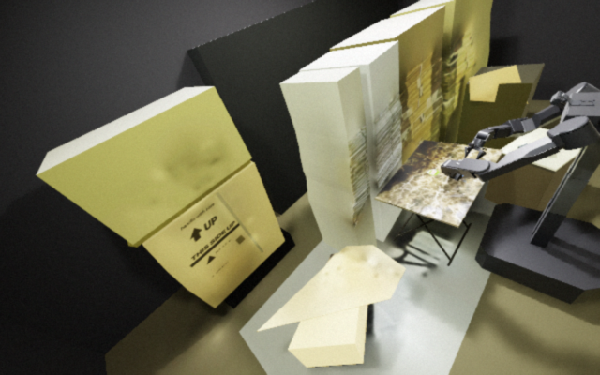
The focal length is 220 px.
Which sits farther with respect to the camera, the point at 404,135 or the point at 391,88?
the point at 404,135

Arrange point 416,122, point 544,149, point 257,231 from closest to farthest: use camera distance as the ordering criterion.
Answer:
point 544,149, point 257,231, point 416,122

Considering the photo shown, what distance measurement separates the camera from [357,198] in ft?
5.59

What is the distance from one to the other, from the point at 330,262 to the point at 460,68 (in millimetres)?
2536

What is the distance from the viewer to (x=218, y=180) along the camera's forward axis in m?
1.69

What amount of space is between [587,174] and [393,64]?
124.9cm

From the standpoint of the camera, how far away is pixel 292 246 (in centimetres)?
254.4

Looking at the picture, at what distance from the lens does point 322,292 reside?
1598mm

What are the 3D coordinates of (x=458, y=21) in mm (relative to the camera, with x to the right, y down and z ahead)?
(1494, -1565, 2082)

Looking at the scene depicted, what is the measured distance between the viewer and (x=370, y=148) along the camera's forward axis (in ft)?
5.39

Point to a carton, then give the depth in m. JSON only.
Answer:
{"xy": [182, 149], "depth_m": 1.451}

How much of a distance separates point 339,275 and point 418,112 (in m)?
1.74

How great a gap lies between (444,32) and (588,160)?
1.64 m

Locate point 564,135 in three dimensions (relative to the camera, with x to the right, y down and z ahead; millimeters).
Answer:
(1239, -243, 1036)

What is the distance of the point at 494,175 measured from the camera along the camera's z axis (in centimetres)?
125.0

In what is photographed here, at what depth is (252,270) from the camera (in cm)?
220.1

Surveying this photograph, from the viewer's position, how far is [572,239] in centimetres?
160.0

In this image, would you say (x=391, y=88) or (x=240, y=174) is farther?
(x=240, y=174)
